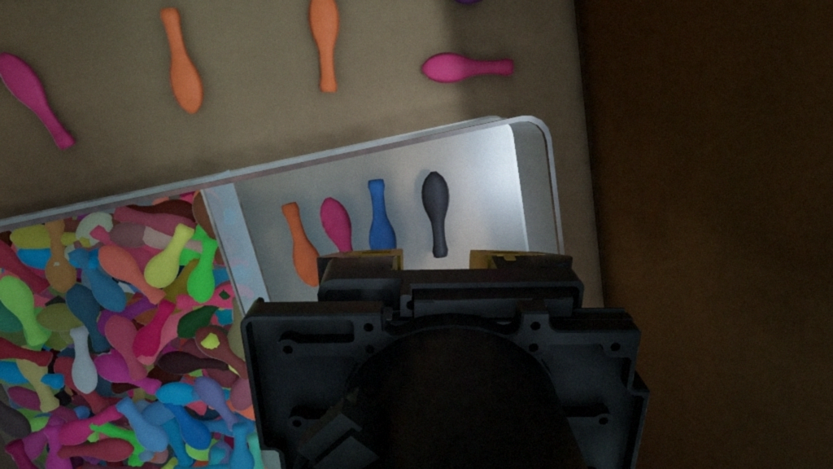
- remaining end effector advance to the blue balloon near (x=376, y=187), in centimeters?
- Roughly 4.5 cm.
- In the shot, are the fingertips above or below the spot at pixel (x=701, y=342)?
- The fingertips appear above the spot at pixel (x=701, y=342) in the shot.
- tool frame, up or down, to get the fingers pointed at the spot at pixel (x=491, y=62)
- The gripper should go up.
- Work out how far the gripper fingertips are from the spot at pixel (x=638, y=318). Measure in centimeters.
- The spot at pixel (x=638, y=318) is 13.0 cm away.
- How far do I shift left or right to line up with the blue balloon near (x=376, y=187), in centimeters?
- 3.0 cm to the left, approximately.
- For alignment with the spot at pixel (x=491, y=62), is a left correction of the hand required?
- no
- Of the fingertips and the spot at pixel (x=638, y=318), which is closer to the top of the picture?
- The fingertips are closer to the top edge than the spot at pixel (x=638, y=318).
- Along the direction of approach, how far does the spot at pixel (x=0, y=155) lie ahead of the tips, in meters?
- 0.036 m along the approach axis.
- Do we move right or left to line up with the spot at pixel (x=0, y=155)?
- It's left for the spot at pixel (x=0, y=155).
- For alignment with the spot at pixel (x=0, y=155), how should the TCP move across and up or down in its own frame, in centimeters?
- It's 21.5 cm to the left and 4.3 cm up.
